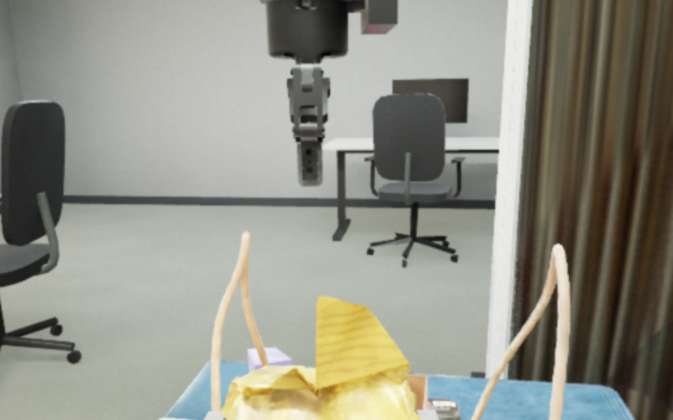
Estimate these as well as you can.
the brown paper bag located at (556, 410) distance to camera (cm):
17
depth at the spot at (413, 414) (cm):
15
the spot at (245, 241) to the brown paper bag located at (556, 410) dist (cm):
14
